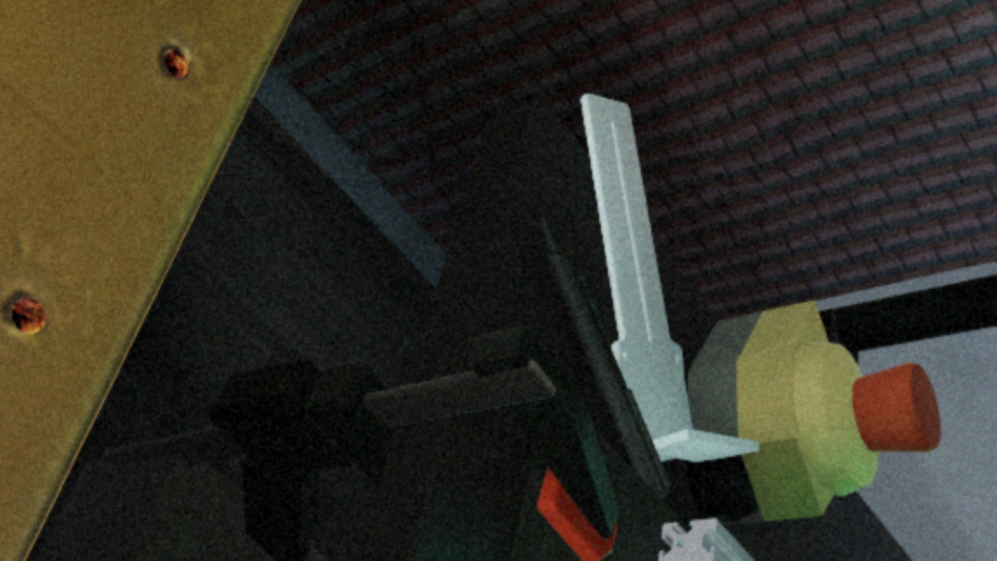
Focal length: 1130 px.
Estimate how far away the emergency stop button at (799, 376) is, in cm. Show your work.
Physical size: about 10.3 cm
Edges: (785, 305), (826, 508)
Apparent size = sqrt((826 - 785)^2 + (508 - 305)^2) = 207 px
Distance from the camera = focal length * physical size / apparent size = 1130 * 10.3 / 207 = 56.2 cm
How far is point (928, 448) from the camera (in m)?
0.502
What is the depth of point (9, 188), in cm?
23.8
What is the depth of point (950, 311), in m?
0.760
